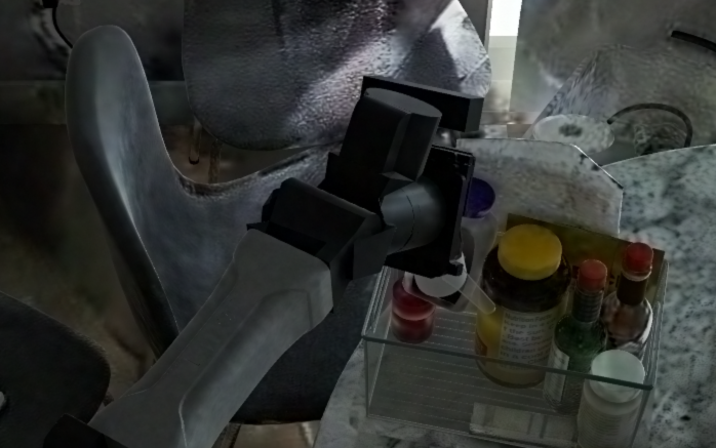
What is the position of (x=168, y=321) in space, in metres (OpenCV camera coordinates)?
(-0.201, 0.103, 1.570)

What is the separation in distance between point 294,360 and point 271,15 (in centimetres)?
66.4

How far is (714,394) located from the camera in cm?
140.7

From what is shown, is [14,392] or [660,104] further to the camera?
[660,104]

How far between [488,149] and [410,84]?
20.9cm

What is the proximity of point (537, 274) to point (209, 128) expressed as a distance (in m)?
0.88

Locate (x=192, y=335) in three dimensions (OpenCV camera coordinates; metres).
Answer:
(-0.105, 0.071, 0.935)

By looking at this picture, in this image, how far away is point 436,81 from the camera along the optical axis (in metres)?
2.12

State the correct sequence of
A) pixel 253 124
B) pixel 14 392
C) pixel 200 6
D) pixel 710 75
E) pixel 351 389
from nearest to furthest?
pixel 351 389 → pixel 14 392 → pixel 253 124 → pixel 200 6 → pixel 710 75

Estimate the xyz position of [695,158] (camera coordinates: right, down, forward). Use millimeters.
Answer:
(368, -71, 1628)

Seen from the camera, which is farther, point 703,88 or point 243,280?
point 703,88

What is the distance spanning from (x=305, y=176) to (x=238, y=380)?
1092 mm

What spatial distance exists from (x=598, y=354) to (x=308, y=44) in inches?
39.86

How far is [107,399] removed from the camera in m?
1.83

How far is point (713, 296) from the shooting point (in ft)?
4.89

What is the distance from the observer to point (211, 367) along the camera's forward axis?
3.016 ft

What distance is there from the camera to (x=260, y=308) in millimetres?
947

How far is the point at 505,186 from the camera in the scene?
132.9cm

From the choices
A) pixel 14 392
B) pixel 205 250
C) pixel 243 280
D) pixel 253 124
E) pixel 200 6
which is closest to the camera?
pixel 243 280

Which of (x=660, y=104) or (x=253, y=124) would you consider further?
(x=660, y=104)

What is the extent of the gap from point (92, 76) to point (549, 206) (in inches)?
22.49

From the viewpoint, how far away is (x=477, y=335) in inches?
54.57

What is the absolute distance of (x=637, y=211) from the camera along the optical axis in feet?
5.16
